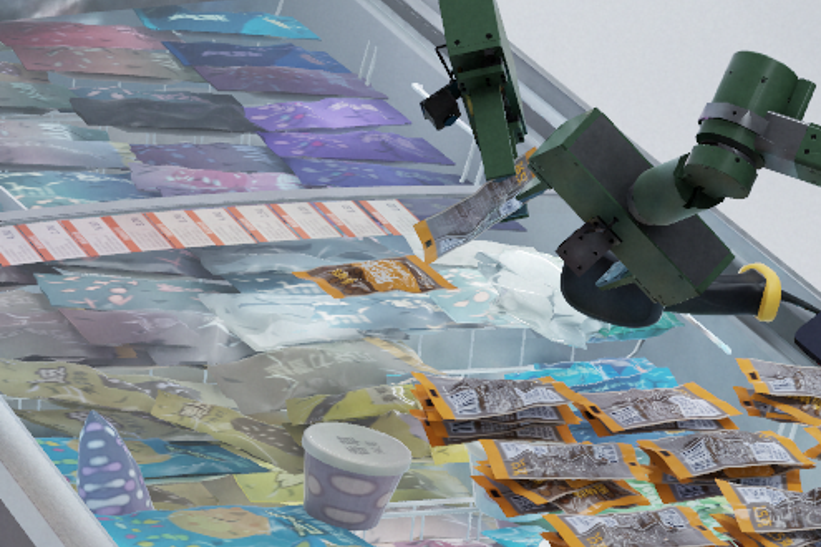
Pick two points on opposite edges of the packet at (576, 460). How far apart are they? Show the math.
Physical size: about 11.3 cm
Edges: (487, 458), (636, 462)
Size in the image = sqrt((636 - 487)^2 + (462 - 458)^2) = 149 px
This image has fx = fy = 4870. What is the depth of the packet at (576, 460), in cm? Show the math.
Distance = focal length * physical size / size in the image = 4870 * 11.3 / 149 = 369.3 cm
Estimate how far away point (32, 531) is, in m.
3.492
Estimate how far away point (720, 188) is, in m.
3.487
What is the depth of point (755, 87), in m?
3.474
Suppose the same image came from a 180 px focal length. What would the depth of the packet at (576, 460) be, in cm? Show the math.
Distance = focal length * physical size / size in the image = 180 * 11.3 / 149 = 13.7 cm
